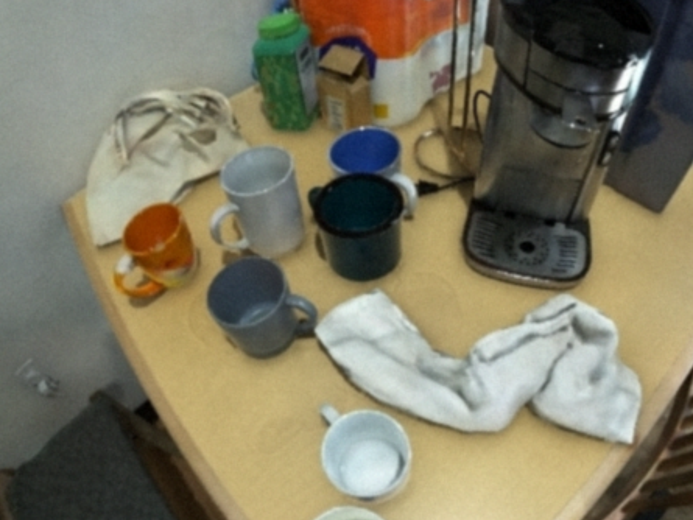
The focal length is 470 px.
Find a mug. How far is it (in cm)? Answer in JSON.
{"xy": [383, 447], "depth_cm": 45.9}
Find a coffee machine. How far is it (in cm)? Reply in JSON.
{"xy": [611, 55], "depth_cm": 30.5}
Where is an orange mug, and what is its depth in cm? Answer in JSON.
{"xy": [147, 246], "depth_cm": 55.3}
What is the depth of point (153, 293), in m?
0.542
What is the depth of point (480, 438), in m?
0.468
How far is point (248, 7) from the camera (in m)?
0.699
